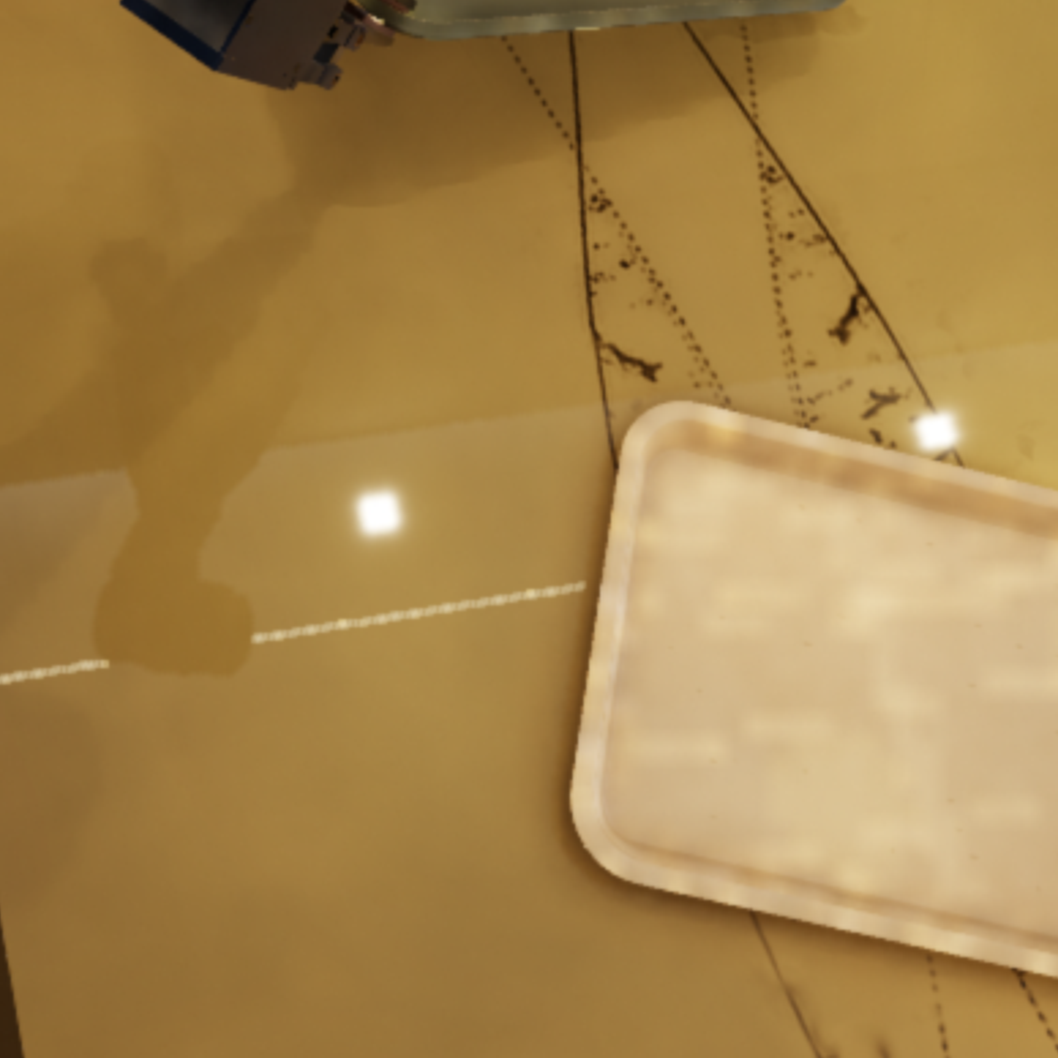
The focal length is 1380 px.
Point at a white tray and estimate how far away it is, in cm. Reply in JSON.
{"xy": [923, 715], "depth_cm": 65.1}
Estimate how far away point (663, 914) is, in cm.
60.6
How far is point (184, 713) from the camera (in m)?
0.607
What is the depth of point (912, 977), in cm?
61.2
